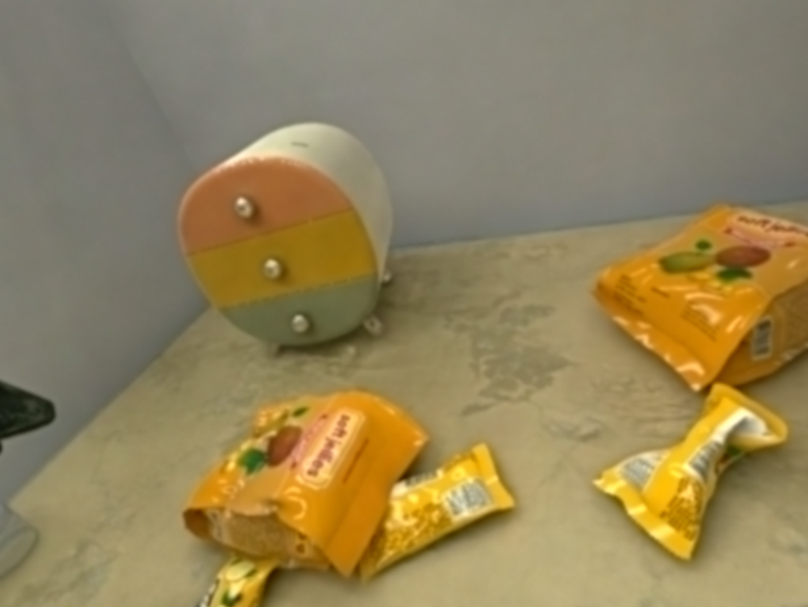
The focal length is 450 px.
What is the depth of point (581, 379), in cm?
40.8
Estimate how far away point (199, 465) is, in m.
0.486
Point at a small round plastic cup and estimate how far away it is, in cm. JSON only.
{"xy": [11, 545], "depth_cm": 44.6}
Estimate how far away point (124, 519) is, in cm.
45.8
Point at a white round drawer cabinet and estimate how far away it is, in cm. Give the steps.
Location: (288, 250)
Edge pixels: (269, 133), (307, 343)
Size in the image = √((307 − 269)² + (343 − 133)²) = 213 px
Actual size ≈ 26.0 cm
Depth = focal length × actual size / size in the image = 450 × 26.0 / 213 = 54.9 cm
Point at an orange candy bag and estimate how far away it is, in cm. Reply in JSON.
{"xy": [750, 317], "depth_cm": 32.6}
